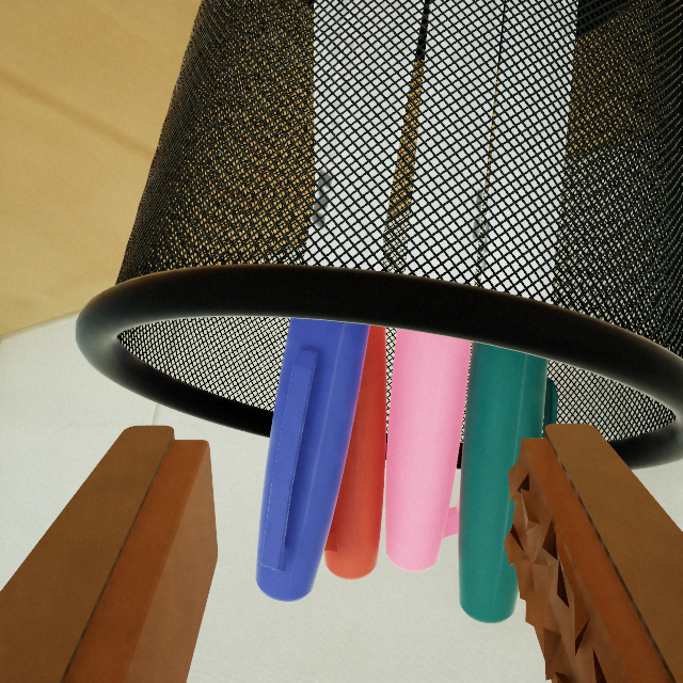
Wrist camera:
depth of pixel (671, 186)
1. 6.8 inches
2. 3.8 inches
2. 3.8 inches
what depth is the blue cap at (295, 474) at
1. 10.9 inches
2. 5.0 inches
2. 5.0 inches
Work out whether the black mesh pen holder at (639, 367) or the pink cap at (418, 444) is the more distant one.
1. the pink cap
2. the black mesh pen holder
1. the pink cap
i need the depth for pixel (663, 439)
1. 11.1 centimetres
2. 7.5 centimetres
1. 11.1 centimetres
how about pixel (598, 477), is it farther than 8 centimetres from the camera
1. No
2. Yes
1. No
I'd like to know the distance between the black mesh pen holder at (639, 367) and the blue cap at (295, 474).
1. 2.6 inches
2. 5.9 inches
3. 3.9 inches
1. 2.6 inches
